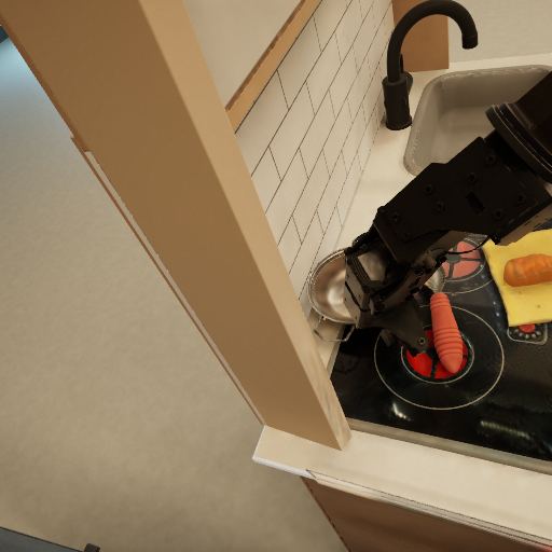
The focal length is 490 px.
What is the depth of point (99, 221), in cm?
199.8
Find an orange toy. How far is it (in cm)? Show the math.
Location: (530, 272)
Edge pixels: (527, 255), (527, 285)
Span in pixels = 285 - 255 = 30 px
True span ≈ 2.8 cm
Distance = focal length · true span / span in pixels = 490 · 2.8 / 30 = 45.7 cm
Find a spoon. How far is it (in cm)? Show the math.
Location: (449, 334)
Edge pixels: (432, 323), (454, 318)
Span in pixels = √((454 - 432)² + (323 - 318)²) = 23 px
True span ≈ 2.0 cm
Distance = focal length · true span / span in pixels = 490 · 2.0 / 23 = 42.6 cm
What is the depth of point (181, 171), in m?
0.206
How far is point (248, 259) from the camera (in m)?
0.235
